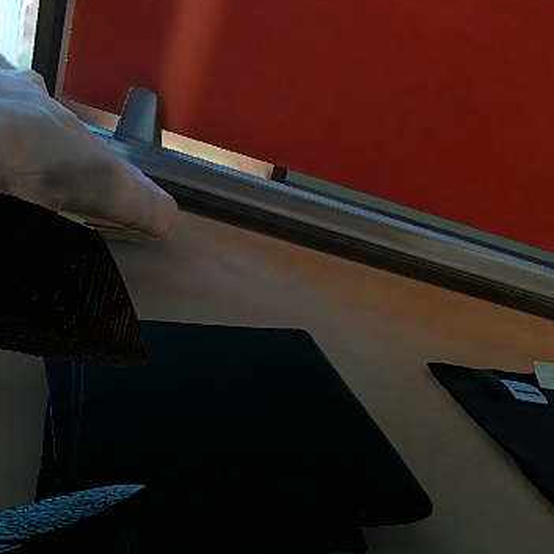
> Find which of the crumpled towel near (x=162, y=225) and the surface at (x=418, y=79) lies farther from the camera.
The farther one is the surface at (x=418, y=79).
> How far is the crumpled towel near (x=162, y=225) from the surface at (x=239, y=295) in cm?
approx 11.7 centimetres
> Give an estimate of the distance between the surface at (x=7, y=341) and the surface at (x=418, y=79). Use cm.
~77.8 centimetres
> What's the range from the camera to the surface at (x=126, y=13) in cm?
Estimated at 86.2 centimetres.
